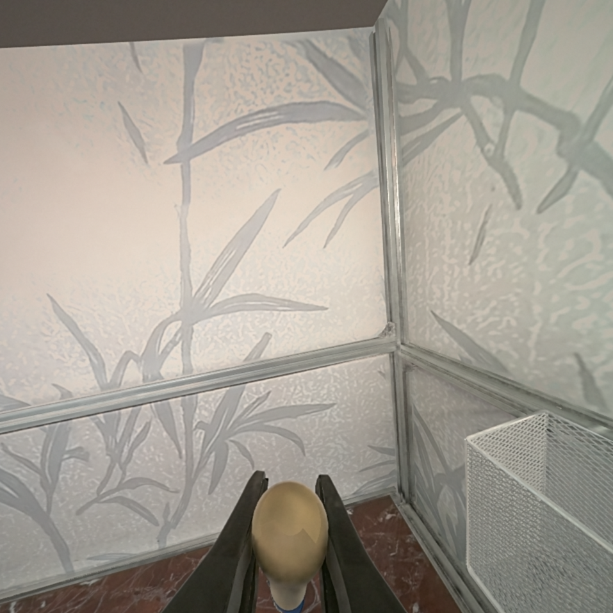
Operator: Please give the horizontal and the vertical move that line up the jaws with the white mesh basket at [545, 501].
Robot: Move the gripper 7.0 in to the right and 3.1 in down.
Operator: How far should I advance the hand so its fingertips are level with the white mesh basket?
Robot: Roughly 2.1 in ahead of the tips.
